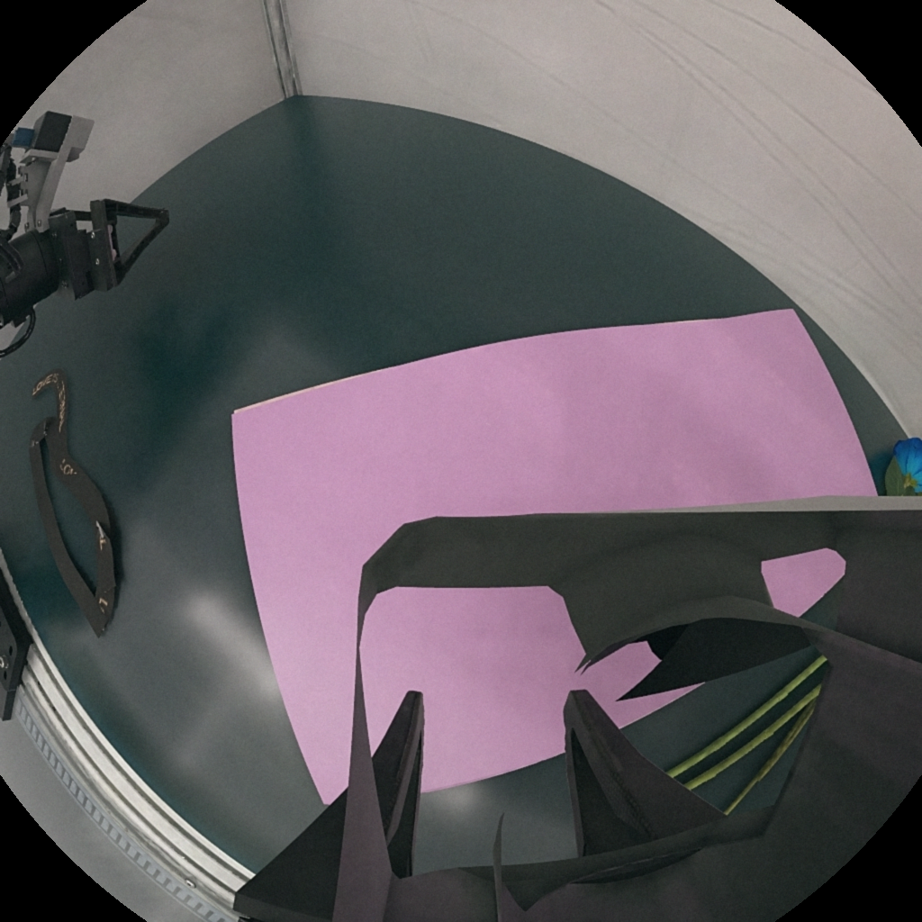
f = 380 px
how much to nudge the hand left or right for the black ribbon strap seen at (74, 478)
(Unit: centimetres) Round it.
=> left by 32 centimeters
Say which of the spot at (612, 302) and the spot at (184, 655) is closer to the gripper's fingertips.
=> the spot at (184, 655)
fingers to the spot at (154, 579) how far
(Unit: centimetres) Round it.
=> 22 centimeters
Which one, up or down in the camera frame, makes the tool point straight at the black ribbon strap seen at (74, 478)?
=> up
